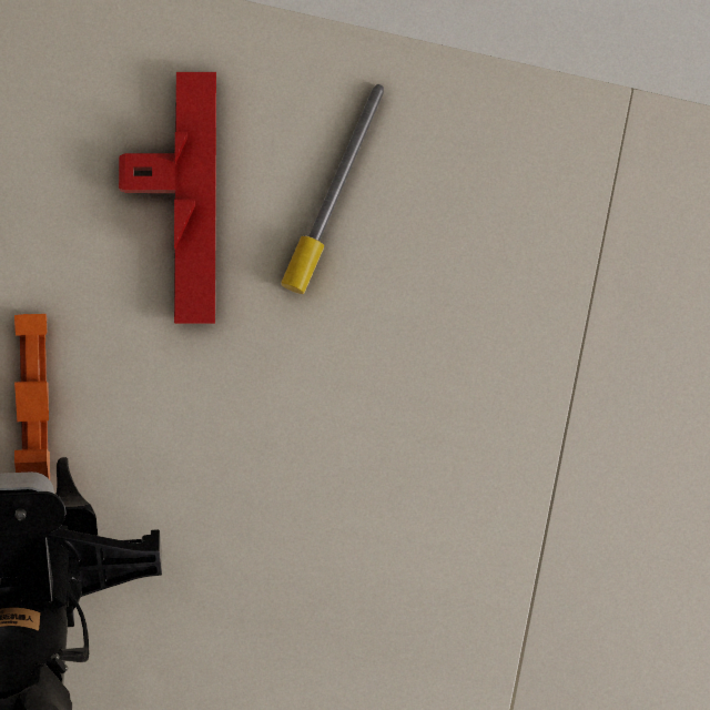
Distance, the surface at (570, 221) to the orange bar near (34, 326)? Roughly is fine. 1 ft.
depth of the divider near (185, 168)
Roughly is fine. 5 ft.
So is the orange bar near (34, 326) further from the camera than 10 ft, would you say? (Y/N) N.
Let me know the depth of the axle near (311, 249). Roughly is fine. 5 ft.
How far from the surface at (489, 82) is the surface at (95, 382)? Roughly is fine. 1 ft.
